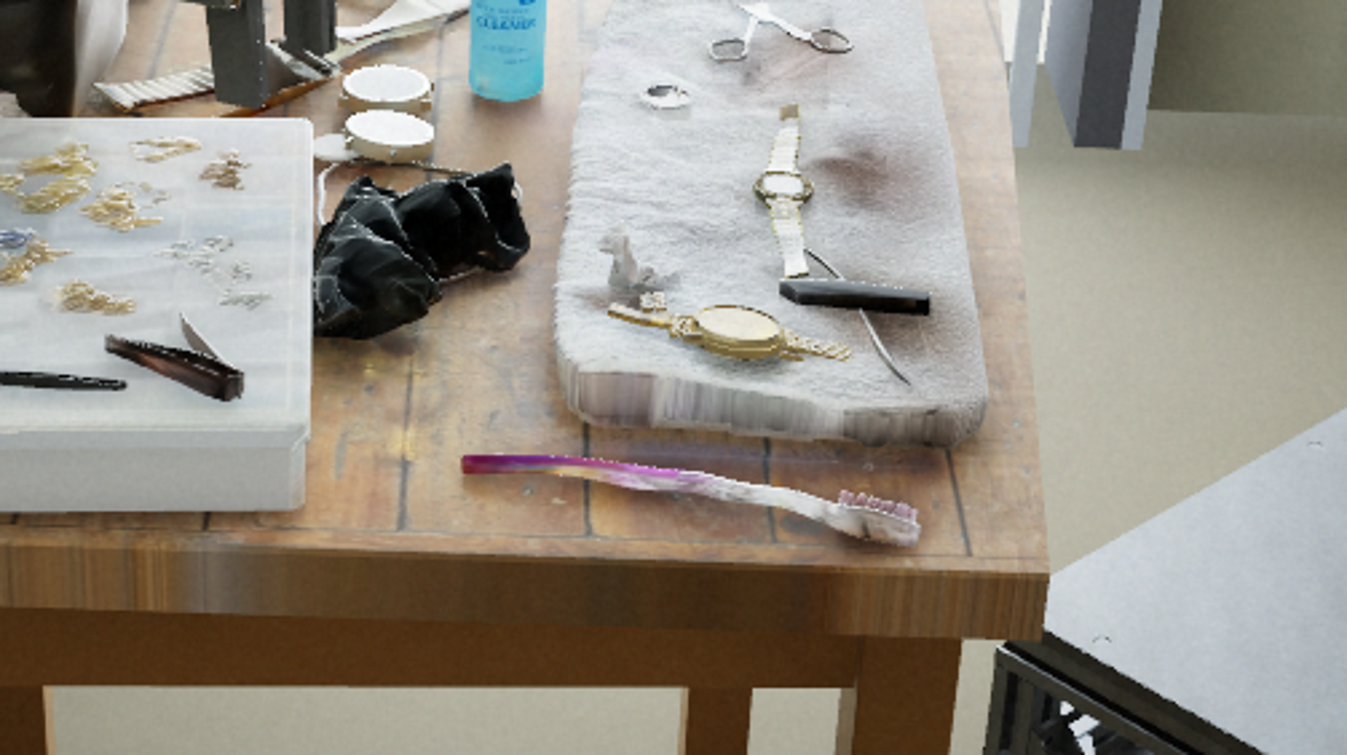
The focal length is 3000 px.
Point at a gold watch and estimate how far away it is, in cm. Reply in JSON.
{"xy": [777, 196], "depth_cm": 144.7}
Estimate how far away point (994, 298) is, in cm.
141.3
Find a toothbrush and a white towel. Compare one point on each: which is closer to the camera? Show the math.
Toothbrush: pixel (860, 515), depth ≈ 122.3 cm
White towel: pixel (636, 148), depth ≈ 149.9 cm
Compare the depths: 122.3 < 149.9
Answer: toothbrush
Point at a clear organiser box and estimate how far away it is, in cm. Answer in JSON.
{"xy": [226, 448], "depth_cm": 121.3}
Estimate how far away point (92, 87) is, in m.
1.575
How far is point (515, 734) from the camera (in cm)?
225.6
